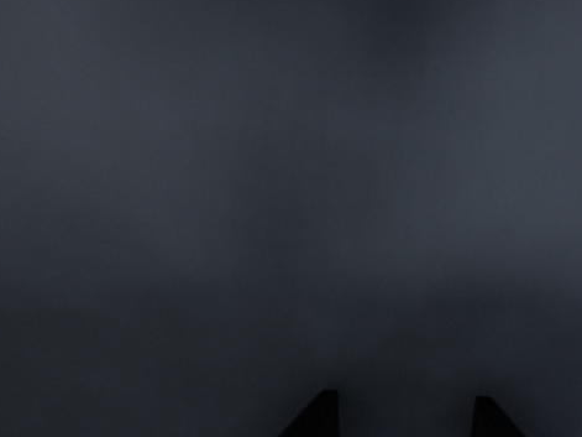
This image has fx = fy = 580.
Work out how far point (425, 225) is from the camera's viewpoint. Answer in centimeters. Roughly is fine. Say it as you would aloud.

nine centimetres

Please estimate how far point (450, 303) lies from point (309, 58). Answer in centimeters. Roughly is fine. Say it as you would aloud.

five centimetres

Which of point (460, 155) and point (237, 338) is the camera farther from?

point (237, 338)

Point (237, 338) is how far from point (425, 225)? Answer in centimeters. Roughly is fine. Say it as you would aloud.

four centimetres

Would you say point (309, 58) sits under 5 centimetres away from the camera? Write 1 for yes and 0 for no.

0

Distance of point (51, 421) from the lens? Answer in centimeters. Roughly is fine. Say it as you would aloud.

twelve centimetres

